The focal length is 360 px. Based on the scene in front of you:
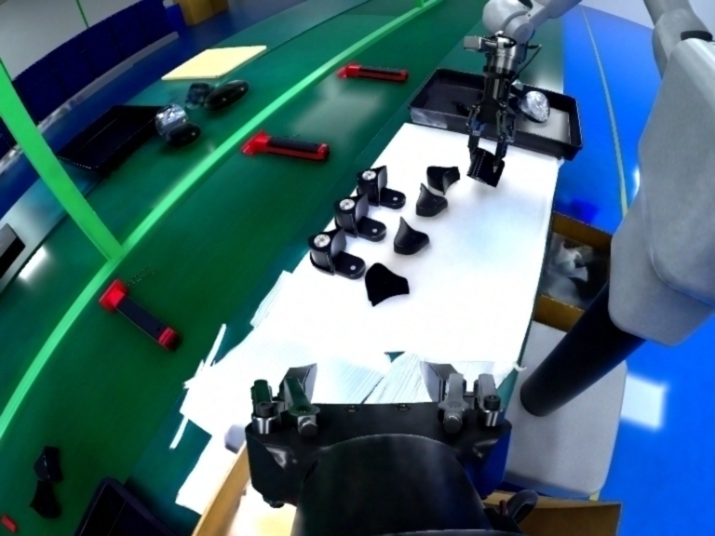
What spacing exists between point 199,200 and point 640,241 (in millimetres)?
892

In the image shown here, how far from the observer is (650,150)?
0.341 metres

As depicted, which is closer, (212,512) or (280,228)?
(212,512)

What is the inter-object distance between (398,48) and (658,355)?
1.715m

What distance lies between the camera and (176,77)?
1.391 meters

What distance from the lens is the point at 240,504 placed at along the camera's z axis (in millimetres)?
400

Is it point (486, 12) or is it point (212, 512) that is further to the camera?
point (486, 12)

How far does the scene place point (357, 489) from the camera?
0.063 metres

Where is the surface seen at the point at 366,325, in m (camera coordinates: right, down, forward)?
(0.014, 0.089, 0.556)

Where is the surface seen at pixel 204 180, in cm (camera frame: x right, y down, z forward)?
(-39.7, -22.8, 85.7)

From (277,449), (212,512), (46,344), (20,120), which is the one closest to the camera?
(277,449)

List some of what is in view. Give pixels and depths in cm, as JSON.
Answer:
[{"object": "black bracket", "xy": [332, 254], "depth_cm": 59.2}, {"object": "black cap", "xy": [389, 283], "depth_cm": 56.1}]

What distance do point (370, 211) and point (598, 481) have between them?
945 mm

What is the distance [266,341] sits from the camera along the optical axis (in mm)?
555

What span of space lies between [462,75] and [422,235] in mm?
697

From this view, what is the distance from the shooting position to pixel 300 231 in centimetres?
69.6

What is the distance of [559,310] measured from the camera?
3.446ft

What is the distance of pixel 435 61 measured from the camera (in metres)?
1.192
